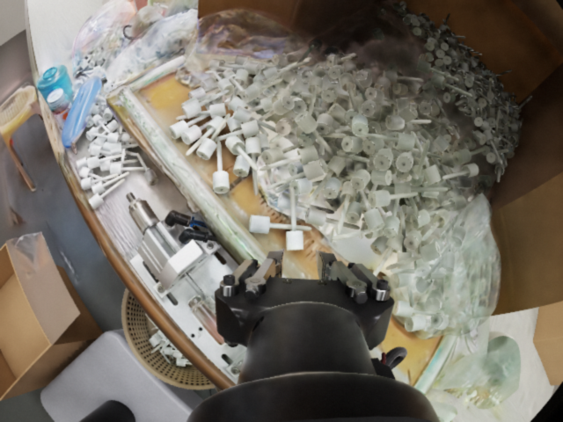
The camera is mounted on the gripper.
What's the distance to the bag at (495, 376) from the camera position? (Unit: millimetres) 359 mm
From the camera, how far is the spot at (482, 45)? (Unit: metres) 0.408 m
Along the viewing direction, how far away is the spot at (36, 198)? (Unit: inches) 34.0 in
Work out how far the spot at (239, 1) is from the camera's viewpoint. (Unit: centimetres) 30.2 cm
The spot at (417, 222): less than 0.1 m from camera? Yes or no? No
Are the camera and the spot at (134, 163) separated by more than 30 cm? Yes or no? Yes
